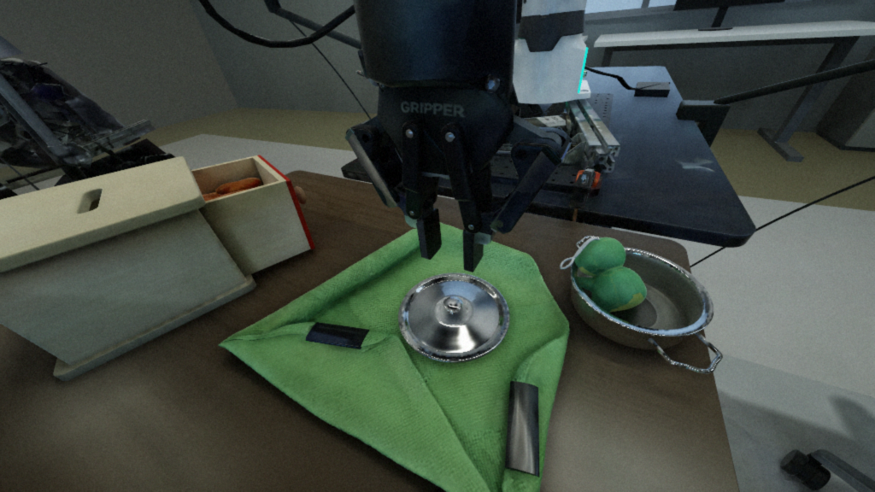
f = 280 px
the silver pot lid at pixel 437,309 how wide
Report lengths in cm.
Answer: Approximately 9.7 centimeters.
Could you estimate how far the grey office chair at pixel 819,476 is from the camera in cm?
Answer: Roughly 63.2 centimeters.
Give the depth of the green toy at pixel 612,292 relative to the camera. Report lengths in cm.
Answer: That's 22.5 centimeters.
